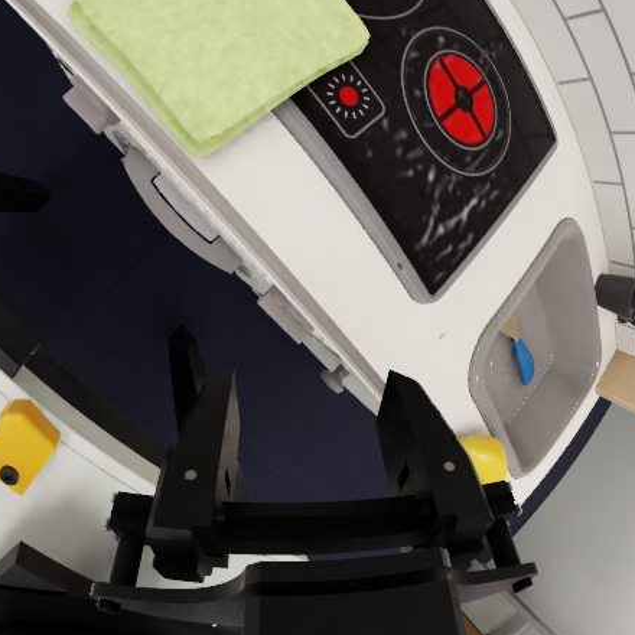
> Along the camera's optical axis, how much farther is the spot at pixel [497, 611] than the spot at pixel [427, 158]?
About 103.5 centimetres
> Along the camera's optical axis, how much farther is the spot at pixel [580, 412] than the spot at pixel [374, 78]?
About 23.0 centimetres
> Along the camera's optical axis, how much farther is the spot at pixel [526, 234] than the spot at pixel [471, 67]?
About 6.2 centimetres
> Could you estimate how far the spot at pixel [186, 303] is from the camera?
About 66.1 centimetres
